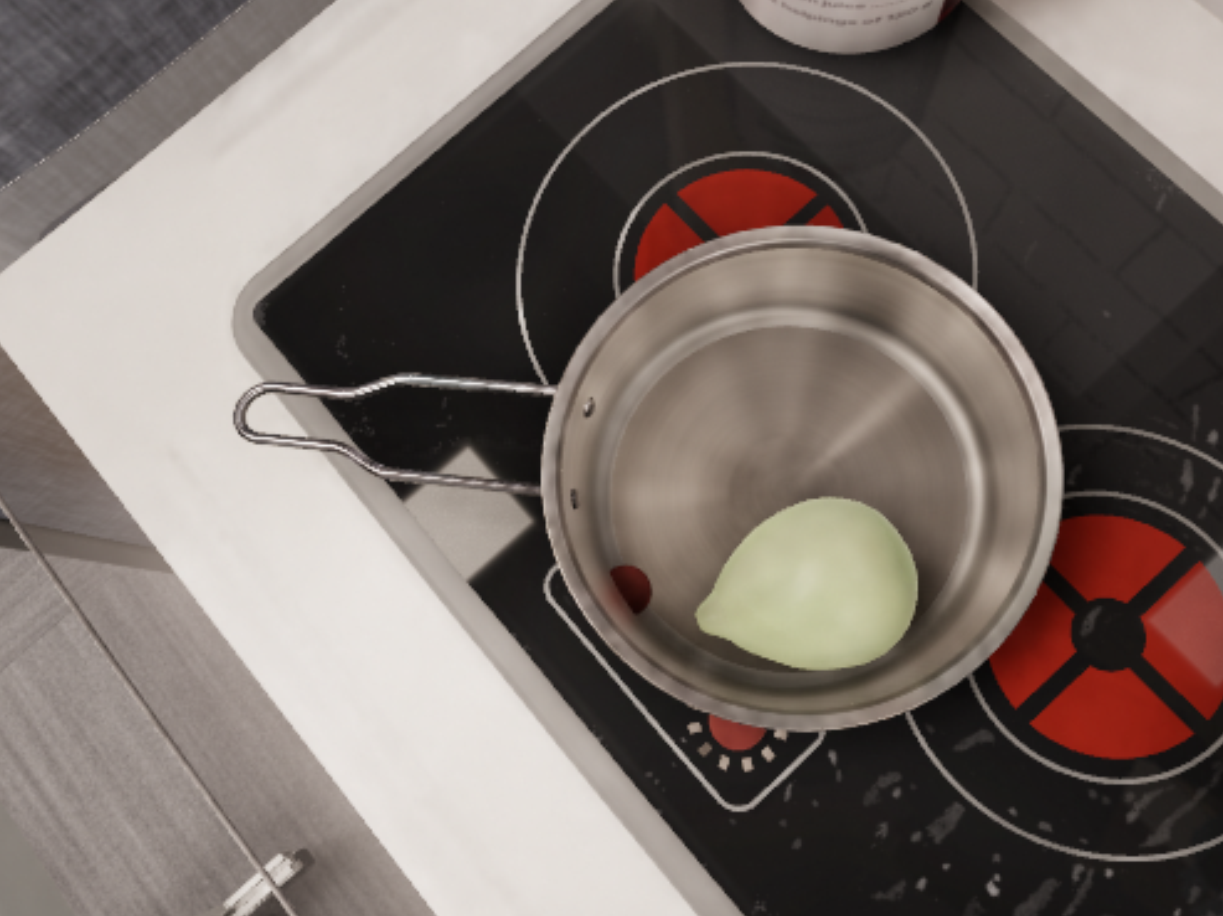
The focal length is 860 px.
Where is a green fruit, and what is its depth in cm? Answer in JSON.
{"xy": [795, 587], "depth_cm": 15.8}
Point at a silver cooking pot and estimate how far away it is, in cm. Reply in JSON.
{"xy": [834, 346], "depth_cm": 19.7}
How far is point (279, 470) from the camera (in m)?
0.21
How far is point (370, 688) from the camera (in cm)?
19.8
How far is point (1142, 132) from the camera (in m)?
0.20
